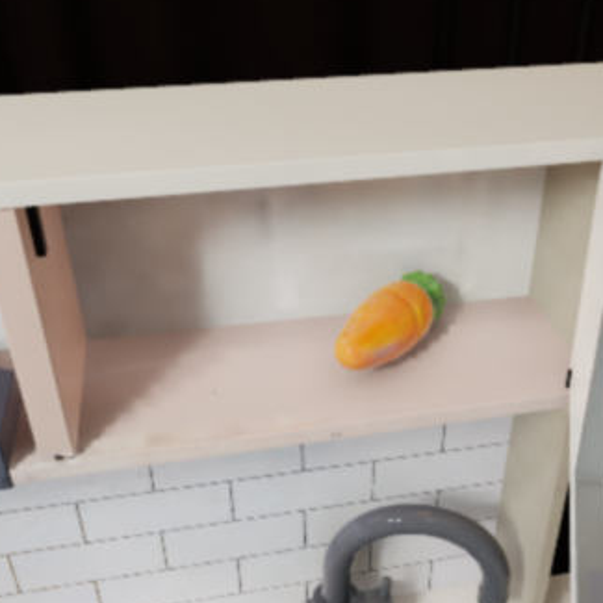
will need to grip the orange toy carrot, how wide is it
About 0.035 m across.

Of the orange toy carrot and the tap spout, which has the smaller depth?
The orange toy carrot, it seems.

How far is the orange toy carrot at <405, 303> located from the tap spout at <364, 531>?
About 0.173 m apart.

